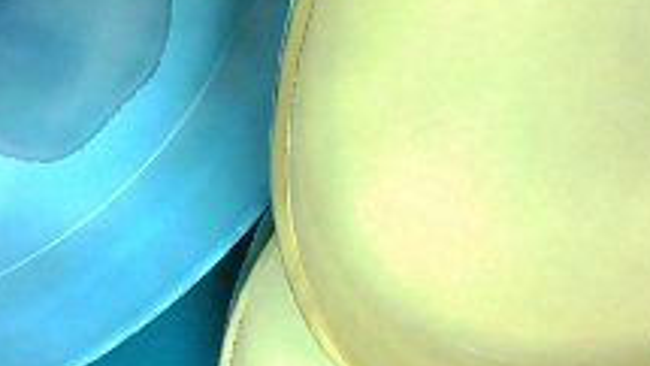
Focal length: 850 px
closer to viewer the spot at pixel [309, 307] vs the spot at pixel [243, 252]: The spot at pixel [309, 307].
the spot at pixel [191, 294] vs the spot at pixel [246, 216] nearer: The spot at pixel [246, 216].
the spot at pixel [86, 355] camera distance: 15.1 centimeters.
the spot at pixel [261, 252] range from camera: 15.3 centimeters.
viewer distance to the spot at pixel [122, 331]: 15.1 centimeters.
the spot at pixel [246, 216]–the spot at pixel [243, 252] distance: 3.6 centimeters.
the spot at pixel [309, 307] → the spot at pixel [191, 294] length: 6.2 centimeters.
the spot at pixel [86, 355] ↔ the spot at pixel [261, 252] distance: 3.6 centimeters.
